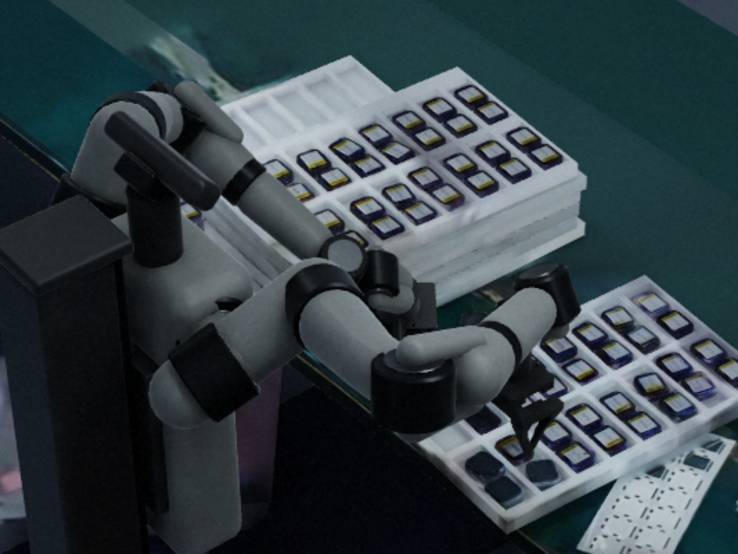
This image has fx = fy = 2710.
### Farther one, the white tray at pixel (470, 442) or the spot at pixel (655, 2)?
Comparing how far the white tray at pixel (470, 442) and the spot at pixel (655, 2) are from the camera, the farther is the spot at pixel (655, 2).

### Has the open casing at pixel (590, 423) got more than 5 metres of space between it and the camera?
nope

### Which has the lower depth value, the spot at pixel (223, 222) or the spot at pixel (97, 515)?
Checking the spot at pixel (223, 222) against the spot at pixel (97, 515), the one with less depth is the spot at pixel (97, 515).

### Estimate how far from the lens the spot at pixel (669, 226) is.
In camera coordinates, the spot at pixel (669, 226) has a depth of 3.86 metres.

